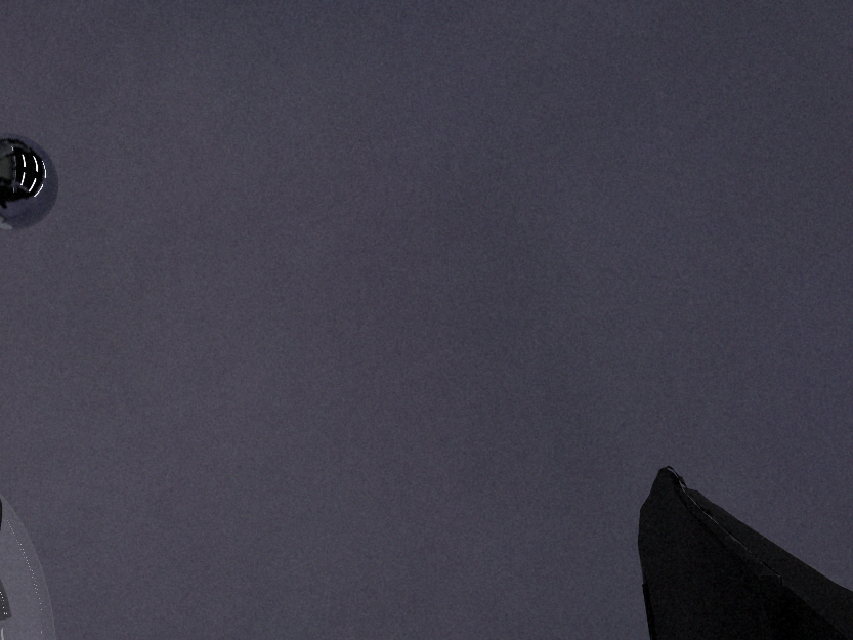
Is the silver wine glass rack seen at column 13, row 199 inside 100 millimeters of the manipulator's finger tips?
1) No 2) Yes
2) Yes
From the tips of the fingers, how far forward along the approach axis is the surface at column 479, row 410?
1) 242 millimeters 2) 385 millimeters
1) 242 millimeters
how much further forward from fingertips to the surface at column 80, row 606
1) 92 millimeters 2) 170 millimeters
2) 170 millimeters
From the wrist camera, does the surface at column 479, row 410 show up left or right of the gripper?
1) left 2) right
2) right
Looking at the image, how far left or right of the fingertips is the surface at column 80, row 606?
1) left by 152 millimeters 2) right by 152 millimeters
1) left by 152 millimeters
